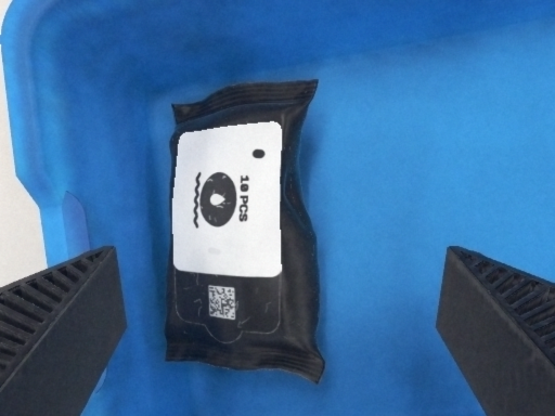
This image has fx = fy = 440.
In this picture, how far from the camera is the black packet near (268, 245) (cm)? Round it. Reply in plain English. About 18 centimeters from the camera.
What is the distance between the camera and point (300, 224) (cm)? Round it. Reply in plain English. Around 19 centimeters.
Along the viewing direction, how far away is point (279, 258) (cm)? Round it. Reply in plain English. Somewhere near 18 centimeters.
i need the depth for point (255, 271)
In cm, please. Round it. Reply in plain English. About 18 centimeters from the camera.
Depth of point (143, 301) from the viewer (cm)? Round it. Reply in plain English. Around 20 centimeters.
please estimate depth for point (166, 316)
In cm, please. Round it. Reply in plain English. Approximately 21 centimeters.
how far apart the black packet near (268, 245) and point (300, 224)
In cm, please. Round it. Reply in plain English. They're about 2 centimeters apart.
